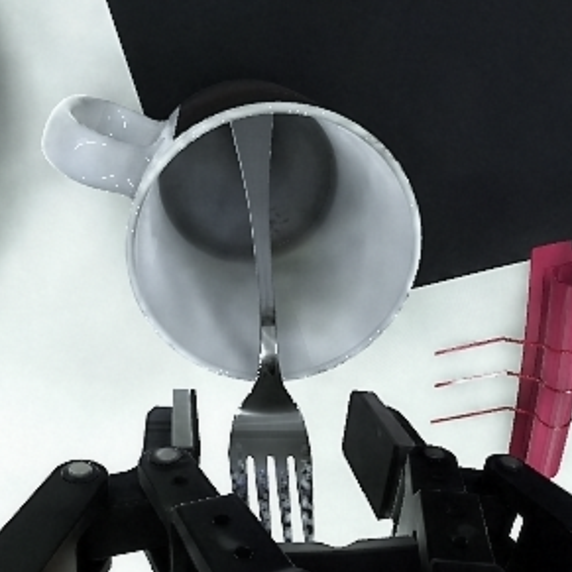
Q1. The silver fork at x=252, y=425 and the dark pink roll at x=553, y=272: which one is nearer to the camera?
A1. silver fork

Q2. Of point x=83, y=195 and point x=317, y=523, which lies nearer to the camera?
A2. point x=83, y=195

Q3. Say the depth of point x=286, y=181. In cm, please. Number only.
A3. 24.6

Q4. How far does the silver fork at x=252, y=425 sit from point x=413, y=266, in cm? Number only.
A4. 7.0

